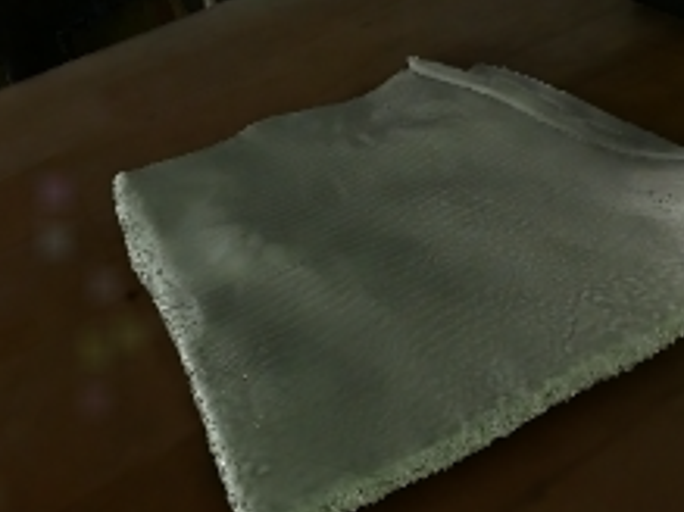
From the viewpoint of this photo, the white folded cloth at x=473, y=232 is 22.8 cm away.
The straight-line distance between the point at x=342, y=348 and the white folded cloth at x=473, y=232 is 7.0 cm.
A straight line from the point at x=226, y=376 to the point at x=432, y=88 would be 19.7 cm long.
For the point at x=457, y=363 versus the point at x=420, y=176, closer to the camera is the point at x=457, y=363.
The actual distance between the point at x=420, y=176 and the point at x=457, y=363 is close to 9.9 cm.
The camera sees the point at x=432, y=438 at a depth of 16.7 cm.
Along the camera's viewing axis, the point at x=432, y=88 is 31.6 cm out.
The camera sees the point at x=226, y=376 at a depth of 18.3 cm.
